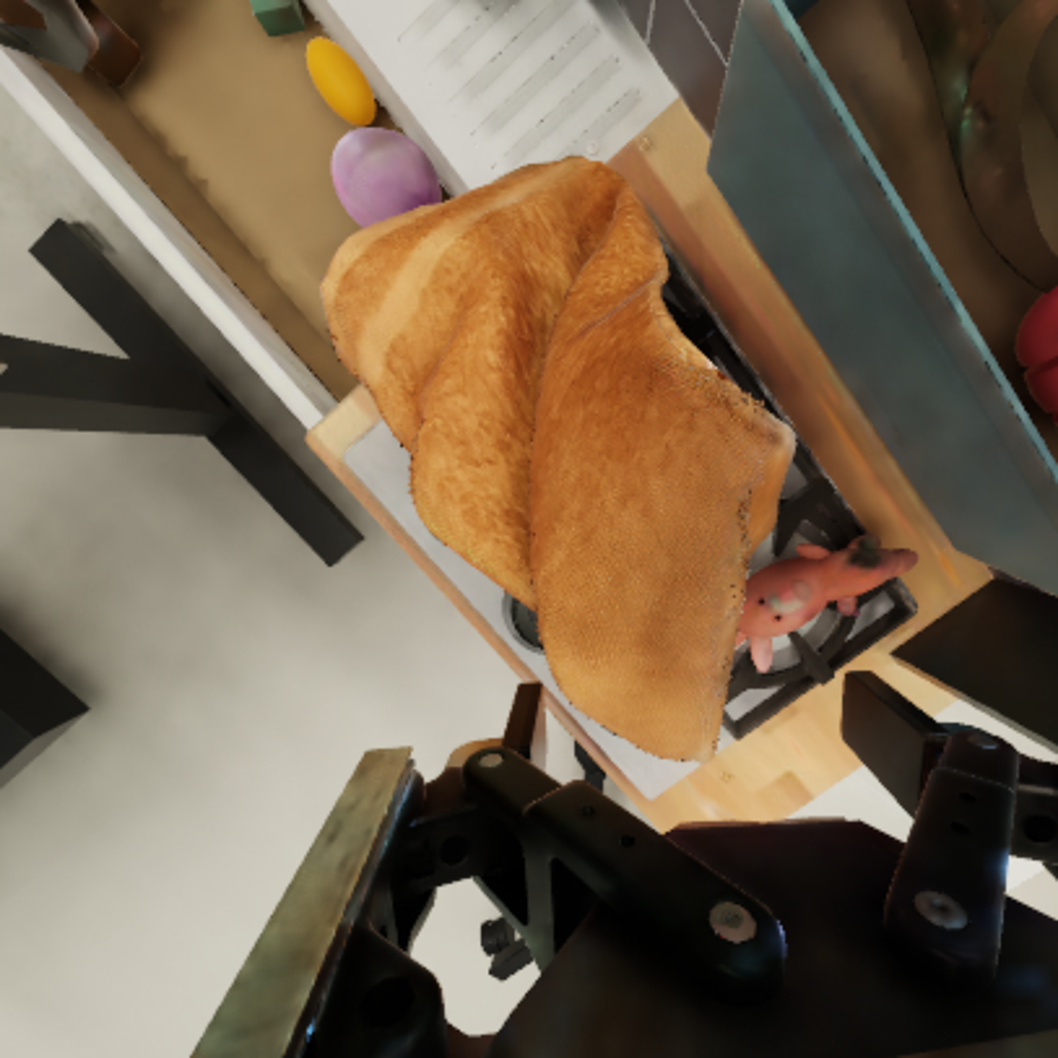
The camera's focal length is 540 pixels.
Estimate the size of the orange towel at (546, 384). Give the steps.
True size ≈ 20.6 cm
Endpoints: (429, 205), (731, 665)
Apparent size = √((731 - 429)² + (665 - 205)²) = 550 px
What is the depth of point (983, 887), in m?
0.069
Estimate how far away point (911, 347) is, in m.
0.197
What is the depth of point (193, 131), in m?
0.358
